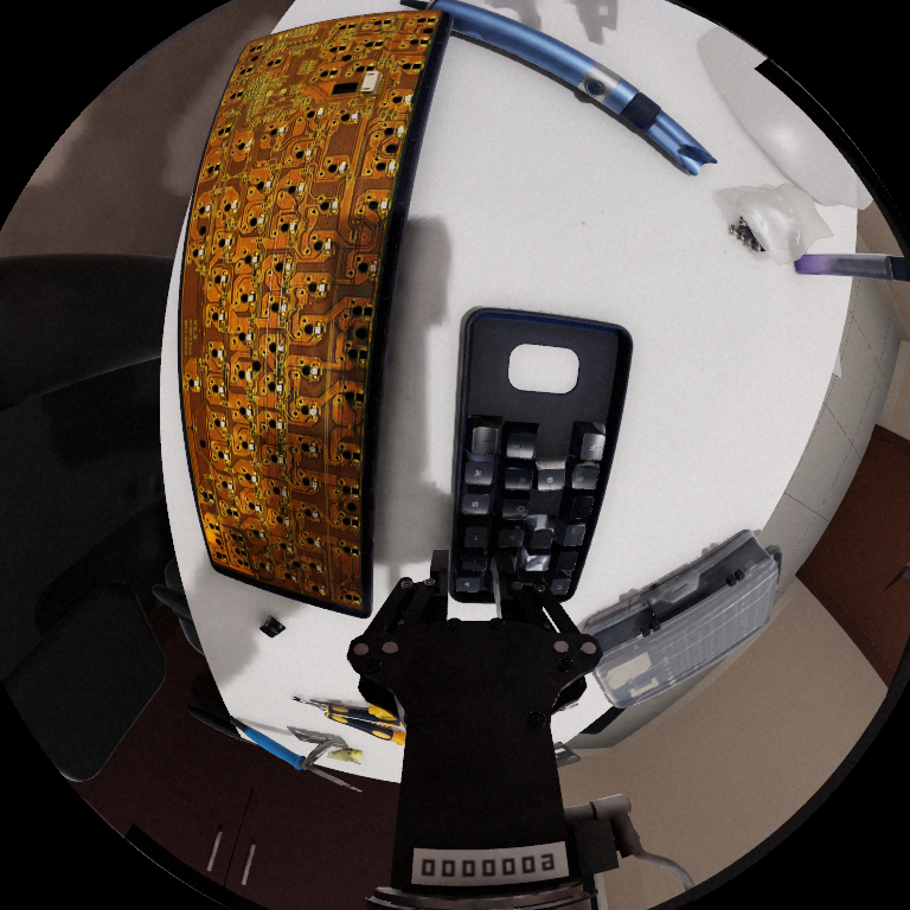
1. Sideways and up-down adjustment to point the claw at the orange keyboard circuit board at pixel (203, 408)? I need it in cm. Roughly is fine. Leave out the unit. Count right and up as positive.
(-15, 8)
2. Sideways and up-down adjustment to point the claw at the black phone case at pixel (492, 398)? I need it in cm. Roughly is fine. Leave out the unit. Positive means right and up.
(1, 8)
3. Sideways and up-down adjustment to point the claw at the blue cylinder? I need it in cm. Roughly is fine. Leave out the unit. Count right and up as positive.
(9, 24)
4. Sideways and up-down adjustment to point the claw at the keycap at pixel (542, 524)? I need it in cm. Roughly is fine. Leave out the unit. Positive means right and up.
(4, 1)
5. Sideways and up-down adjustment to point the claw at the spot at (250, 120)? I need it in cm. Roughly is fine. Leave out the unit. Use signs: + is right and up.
(-11, 24)
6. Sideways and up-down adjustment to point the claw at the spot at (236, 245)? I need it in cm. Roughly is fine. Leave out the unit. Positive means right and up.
(-11, 16)
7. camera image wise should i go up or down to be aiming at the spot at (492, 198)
up
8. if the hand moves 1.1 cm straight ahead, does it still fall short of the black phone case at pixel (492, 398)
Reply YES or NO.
YES
